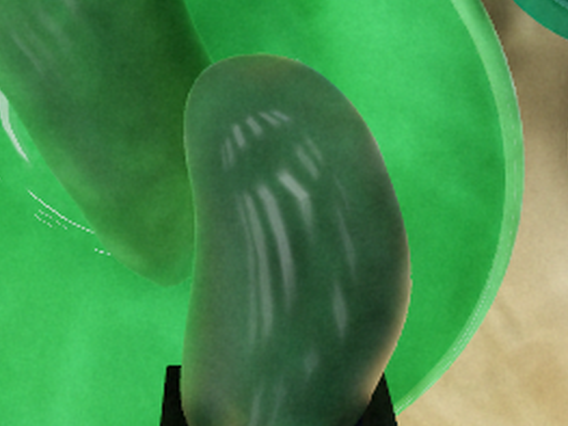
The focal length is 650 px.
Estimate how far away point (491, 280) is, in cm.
13.0
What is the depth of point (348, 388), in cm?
8.1
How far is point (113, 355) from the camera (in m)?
0.193
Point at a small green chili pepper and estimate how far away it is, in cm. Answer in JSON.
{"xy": [251, 357], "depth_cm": 7.7}
